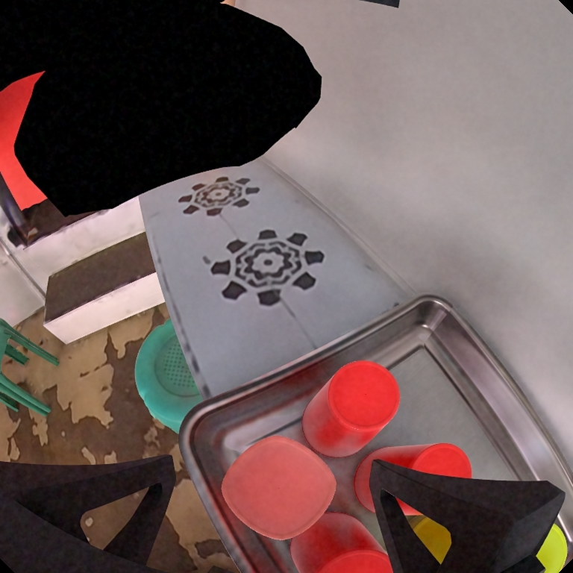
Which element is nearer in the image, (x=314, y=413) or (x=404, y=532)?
(x=404, y=532)

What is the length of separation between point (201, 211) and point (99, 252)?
3.518 feet

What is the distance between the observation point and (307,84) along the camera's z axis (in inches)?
0.57

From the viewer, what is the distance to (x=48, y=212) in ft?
3.557

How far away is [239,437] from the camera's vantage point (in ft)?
0.795

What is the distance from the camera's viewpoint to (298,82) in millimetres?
15

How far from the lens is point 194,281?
14.62 inches

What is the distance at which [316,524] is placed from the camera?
164 mm

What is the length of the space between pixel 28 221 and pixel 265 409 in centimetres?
173.9

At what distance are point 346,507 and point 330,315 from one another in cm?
22.5

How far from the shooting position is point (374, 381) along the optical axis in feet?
0.570

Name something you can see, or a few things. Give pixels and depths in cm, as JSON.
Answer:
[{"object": "green plastic stool", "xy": [7, 385], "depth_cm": 64.2}]

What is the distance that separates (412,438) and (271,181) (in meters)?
0.518

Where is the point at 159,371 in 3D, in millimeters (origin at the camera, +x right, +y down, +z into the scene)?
(-326, 217, 623)

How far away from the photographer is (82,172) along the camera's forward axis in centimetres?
1.4

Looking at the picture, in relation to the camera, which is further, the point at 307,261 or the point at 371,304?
the point at 307,261

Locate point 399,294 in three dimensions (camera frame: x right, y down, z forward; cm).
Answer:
(15.8, 1.1, 35.9)

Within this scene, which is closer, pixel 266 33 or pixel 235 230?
pixel 266 33
